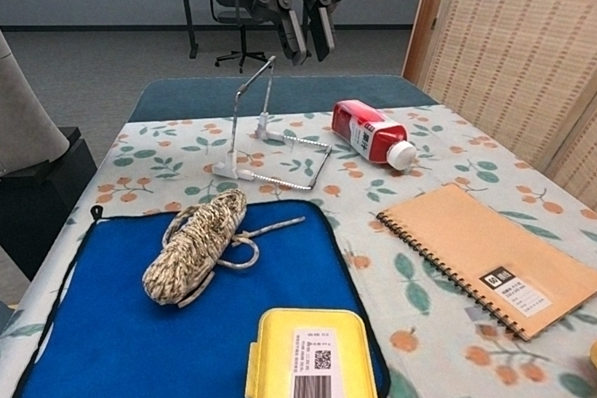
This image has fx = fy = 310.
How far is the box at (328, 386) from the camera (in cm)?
19.0
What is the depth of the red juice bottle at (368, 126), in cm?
50.7
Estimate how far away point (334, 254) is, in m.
0.37
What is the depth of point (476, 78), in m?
0.92
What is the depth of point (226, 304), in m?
0.31
